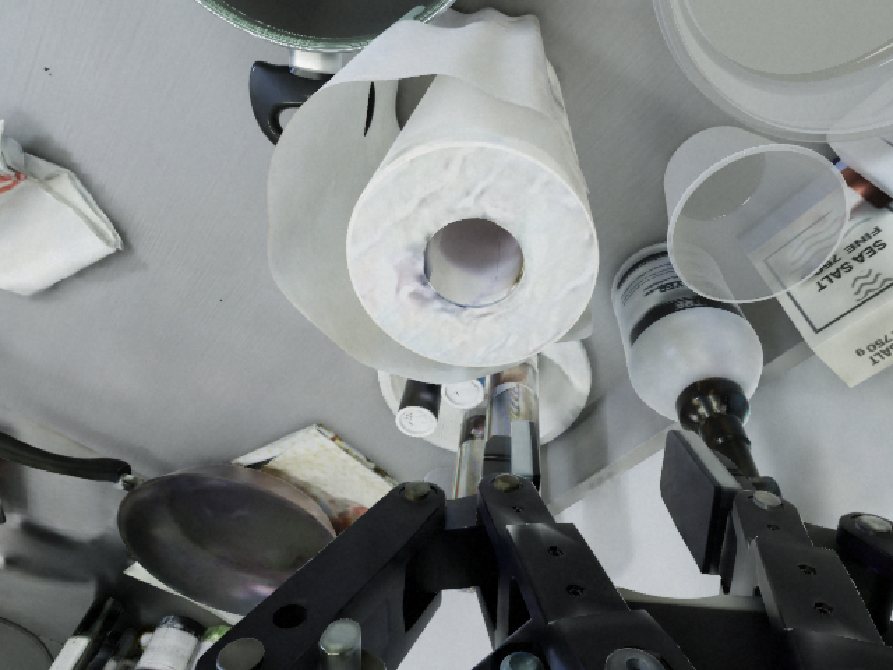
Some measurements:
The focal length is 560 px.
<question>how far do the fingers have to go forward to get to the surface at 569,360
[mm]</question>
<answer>Roughly 416 mm ahead of the tips.</answer>
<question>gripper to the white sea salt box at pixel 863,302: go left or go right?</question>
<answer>My answer: right.</answer>
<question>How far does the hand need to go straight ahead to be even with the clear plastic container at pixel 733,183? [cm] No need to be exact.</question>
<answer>Approx. 36 cm.</answer>
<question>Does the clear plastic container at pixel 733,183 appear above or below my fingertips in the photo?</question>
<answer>In the photo, the clear plastic container at pixel 733,183 is above the fingertips.</answer>
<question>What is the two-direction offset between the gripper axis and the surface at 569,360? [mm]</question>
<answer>It's 43 mm right and 98 mm down in the gripper's frame.</answer>
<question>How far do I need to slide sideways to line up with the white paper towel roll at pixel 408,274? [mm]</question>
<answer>Should be 68 mm left.</answer>
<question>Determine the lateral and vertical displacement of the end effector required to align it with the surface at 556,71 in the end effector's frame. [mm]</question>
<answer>The alignment correction needed for the surface at 556,71 in the gripper's frame is 12 mm right and 164 mm up.</answer>
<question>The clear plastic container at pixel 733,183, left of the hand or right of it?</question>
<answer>Easy: right.</answer>
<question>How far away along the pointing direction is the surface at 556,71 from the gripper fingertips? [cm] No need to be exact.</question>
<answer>33 cm ahead.</answer>
